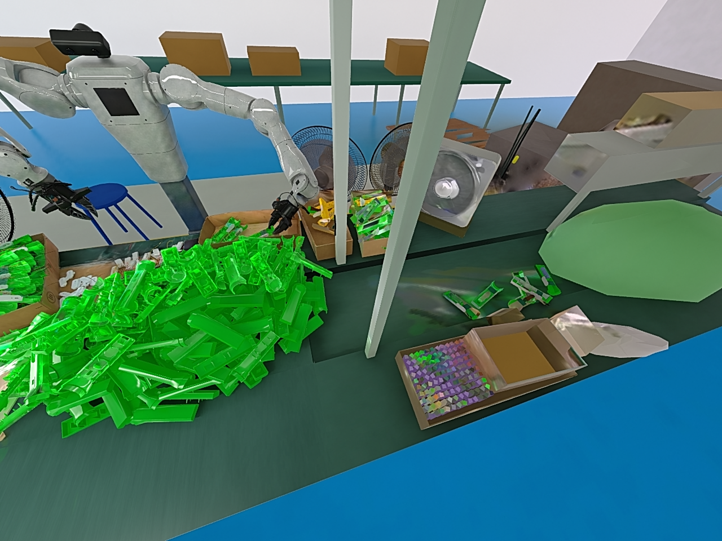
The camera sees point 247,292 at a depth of 0.891 m.
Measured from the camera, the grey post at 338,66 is 0.554 m away.
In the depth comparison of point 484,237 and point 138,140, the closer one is point 138,140.
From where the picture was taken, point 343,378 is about 0.796 m away.
